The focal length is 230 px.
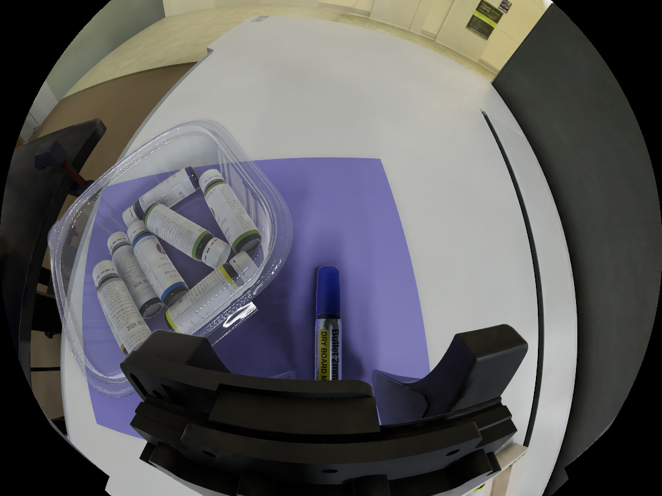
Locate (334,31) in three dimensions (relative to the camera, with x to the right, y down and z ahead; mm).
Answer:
(9, -534, 383)

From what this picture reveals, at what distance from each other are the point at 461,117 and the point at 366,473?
0.459m

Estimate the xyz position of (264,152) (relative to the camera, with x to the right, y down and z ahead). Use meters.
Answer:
(-0.068, -0.098, 0.214)

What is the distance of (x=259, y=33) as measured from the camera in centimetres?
33.4

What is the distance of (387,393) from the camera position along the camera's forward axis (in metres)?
0.100

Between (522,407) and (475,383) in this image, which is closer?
(475,383)

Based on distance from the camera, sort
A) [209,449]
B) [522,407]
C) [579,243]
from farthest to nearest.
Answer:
[579,243], [522,407], [209,449]

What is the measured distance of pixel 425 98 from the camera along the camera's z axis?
0.313 meters

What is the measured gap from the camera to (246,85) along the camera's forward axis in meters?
0.251

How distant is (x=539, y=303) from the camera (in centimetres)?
22.6

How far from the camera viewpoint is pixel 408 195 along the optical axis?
0.225 m

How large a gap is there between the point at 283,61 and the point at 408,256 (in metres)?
0.364

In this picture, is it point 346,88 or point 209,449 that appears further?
point 346,88

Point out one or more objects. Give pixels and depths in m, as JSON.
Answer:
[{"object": "marker", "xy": [324, 369], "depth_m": 0.138}, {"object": "clear plastic container", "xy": [205, 228], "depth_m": 0.108}]

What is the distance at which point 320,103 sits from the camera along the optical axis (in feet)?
0.837

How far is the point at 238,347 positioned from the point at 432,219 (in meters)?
0.216

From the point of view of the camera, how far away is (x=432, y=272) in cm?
20.0

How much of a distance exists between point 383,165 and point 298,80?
191 mm
